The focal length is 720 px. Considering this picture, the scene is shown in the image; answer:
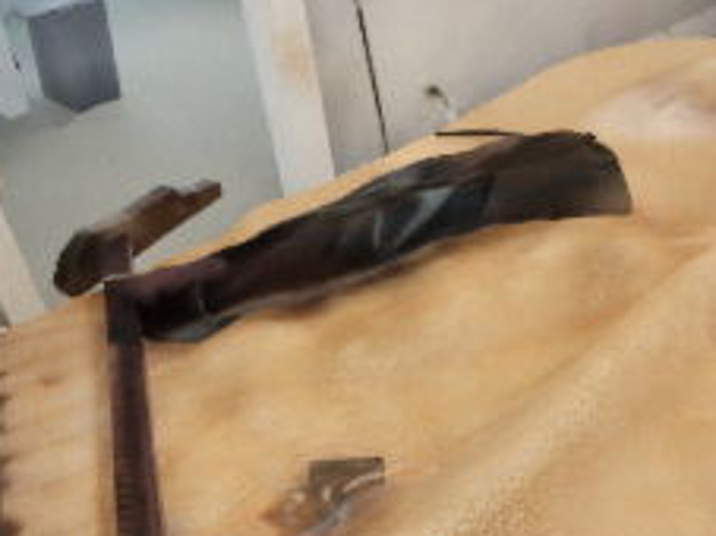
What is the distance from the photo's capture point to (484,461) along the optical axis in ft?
1.256

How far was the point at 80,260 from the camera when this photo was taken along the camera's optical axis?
1.935 ft

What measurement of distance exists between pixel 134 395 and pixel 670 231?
0.395 m

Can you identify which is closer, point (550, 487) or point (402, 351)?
point (550, 487)

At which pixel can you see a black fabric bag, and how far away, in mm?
(563, 171), 571 mm

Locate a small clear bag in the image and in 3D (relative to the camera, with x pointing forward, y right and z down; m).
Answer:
(307, 512), at (0.376, -0.030, 0.125)

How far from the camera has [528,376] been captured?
0.459 metres

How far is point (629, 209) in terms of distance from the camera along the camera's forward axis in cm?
57.5

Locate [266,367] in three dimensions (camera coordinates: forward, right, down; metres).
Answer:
(0.495, -0.068, 0.068)

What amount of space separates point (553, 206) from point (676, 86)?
24.6cm

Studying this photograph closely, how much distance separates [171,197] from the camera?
2.166ft

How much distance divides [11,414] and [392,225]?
31.2 centimetres

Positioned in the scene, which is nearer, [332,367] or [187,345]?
[332,367]

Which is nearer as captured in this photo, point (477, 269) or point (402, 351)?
point (402, 351)

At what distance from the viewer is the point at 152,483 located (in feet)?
1.283

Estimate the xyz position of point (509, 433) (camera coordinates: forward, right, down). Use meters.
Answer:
(0.402, 0.073, 0.086)

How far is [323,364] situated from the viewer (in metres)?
0.492

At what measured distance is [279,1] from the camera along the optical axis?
5.781 feet

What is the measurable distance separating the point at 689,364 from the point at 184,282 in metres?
0.317
